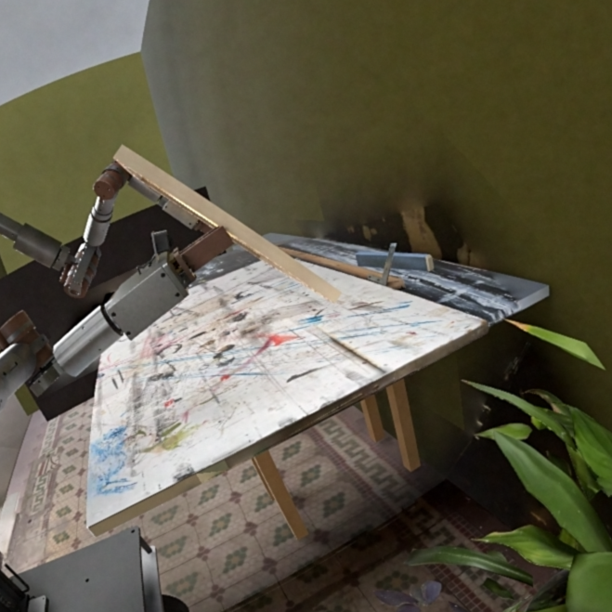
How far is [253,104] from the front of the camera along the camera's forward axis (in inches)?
64.83

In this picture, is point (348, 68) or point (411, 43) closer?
point (411, 43)

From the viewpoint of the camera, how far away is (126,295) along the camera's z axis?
0.428m

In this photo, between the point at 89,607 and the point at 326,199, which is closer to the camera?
the point at 89,607

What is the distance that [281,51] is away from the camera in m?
1.264

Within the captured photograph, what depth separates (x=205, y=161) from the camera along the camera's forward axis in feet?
9.142

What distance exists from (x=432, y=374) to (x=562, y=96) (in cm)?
85.6

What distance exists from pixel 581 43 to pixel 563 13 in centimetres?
5.7

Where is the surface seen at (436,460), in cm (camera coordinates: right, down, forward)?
(44.8, 53.3, 135.6)

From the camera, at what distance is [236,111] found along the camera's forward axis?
187.2 cm

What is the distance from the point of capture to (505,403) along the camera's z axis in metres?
0.911

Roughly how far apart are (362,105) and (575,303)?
704 millimetres

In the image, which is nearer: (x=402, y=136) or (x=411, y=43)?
(x=411, y=43)

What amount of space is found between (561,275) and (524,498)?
2.172 feet

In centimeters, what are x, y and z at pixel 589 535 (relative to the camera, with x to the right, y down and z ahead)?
(26.3, 21.0, 29.2)

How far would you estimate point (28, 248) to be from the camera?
943 millimetres

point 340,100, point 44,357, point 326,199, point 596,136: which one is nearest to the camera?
point 44,357

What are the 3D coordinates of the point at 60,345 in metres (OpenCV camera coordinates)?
(-0.305, 0.038, 0.468)

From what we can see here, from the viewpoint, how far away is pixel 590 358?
1.263 ft

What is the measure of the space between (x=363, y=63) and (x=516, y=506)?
124.8 cm

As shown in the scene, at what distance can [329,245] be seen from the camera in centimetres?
139.5

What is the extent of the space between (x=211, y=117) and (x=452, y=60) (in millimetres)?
1906

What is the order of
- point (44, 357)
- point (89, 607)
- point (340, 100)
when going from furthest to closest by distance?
point (340, 100)
point (89, 607)
point (44, 357)
